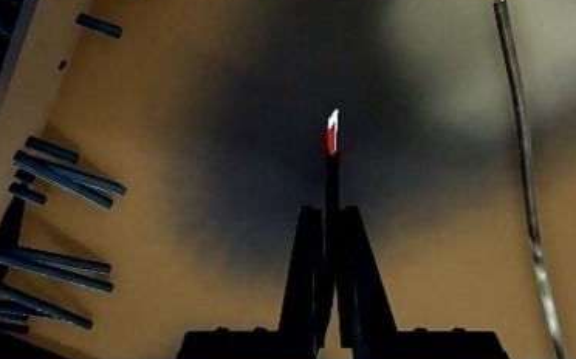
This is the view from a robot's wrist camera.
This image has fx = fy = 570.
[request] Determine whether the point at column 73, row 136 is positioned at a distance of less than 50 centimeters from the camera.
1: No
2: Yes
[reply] 2: Yes
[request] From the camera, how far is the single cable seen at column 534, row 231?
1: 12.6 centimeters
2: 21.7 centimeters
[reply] 2: 21.7 centimeters
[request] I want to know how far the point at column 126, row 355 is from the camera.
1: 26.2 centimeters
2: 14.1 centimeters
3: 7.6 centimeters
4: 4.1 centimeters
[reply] 1: 26.2 centimeters
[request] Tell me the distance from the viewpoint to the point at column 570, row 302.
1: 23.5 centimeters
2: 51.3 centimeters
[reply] 1: 23.5 centimeters
